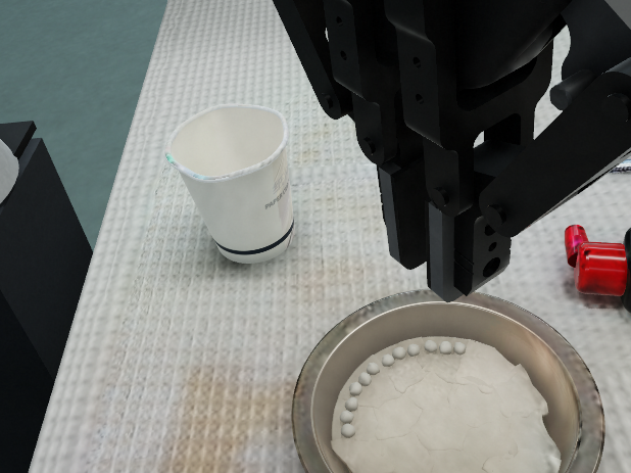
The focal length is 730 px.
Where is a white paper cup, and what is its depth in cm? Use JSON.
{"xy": [241, 175], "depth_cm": 40.5}
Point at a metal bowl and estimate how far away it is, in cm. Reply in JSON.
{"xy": [496, 323], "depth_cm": 36.2}
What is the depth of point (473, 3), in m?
0.137
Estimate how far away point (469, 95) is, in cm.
16.2
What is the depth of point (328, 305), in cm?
42.7
